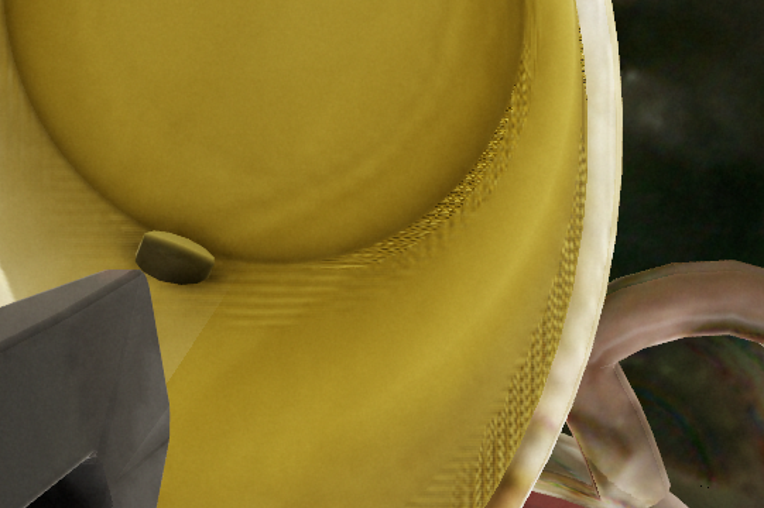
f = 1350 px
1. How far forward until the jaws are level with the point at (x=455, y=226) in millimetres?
153 mm
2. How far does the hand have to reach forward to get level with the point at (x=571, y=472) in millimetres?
156 mm
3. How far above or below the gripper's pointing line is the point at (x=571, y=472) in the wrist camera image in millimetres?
down by 140 mm
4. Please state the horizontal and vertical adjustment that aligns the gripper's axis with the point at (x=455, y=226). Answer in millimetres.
left by 13 mm; down by 75 mm
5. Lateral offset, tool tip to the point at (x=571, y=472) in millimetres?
right by 11 mm
